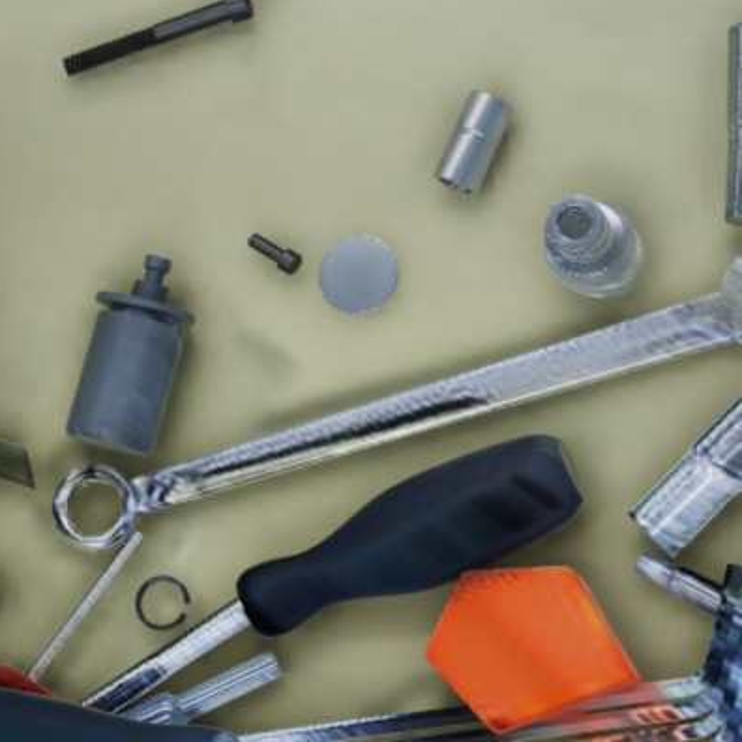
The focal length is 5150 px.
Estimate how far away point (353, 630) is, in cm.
129.2
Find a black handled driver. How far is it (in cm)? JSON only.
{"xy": [491, 508], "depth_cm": 126.2}
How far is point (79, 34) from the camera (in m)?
1.349
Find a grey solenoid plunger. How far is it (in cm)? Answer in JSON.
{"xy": [135, 328], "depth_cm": 130.0}
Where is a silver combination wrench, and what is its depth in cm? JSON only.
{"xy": [160, 491], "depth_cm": 130.7}
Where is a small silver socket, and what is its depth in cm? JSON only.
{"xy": [491, 117], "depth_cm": 130.1}
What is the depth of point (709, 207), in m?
1.293
